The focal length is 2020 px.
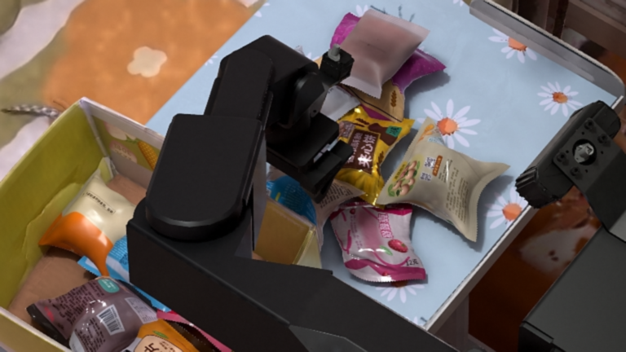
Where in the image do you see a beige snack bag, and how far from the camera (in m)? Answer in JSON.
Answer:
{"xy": [447, 191], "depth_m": 2.134}

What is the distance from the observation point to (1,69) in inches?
100.54

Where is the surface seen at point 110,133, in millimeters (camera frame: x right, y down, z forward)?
(-216, -46, 2162)

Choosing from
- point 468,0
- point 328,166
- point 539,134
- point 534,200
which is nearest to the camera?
point 534,200

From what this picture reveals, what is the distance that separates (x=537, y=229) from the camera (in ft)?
10.026

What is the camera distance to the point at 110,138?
85.44 inches

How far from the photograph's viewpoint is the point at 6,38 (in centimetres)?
258.1

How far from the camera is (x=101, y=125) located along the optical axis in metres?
2.161

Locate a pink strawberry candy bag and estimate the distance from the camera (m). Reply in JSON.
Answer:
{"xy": [377, 231], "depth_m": 2.151}

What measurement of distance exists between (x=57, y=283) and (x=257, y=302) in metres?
0.588

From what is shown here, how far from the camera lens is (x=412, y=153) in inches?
86.16

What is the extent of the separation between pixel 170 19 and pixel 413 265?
1.981ft

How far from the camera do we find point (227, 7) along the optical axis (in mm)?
2582

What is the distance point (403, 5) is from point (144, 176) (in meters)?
0.382

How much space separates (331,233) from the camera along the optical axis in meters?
2.183

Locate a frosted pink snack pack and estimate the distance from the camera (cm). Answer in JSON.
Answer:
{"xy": [386, 50], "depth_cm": 220.4}

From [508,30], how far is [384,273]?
13.80 inches

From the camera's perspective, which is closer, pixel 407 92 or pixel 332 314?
pixel 332 314

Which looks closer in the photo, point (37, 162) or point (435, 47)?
point (37, 162)

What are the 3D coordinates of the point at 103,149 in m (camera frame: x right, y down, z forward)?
(-0.228, -0.029, 2.193)
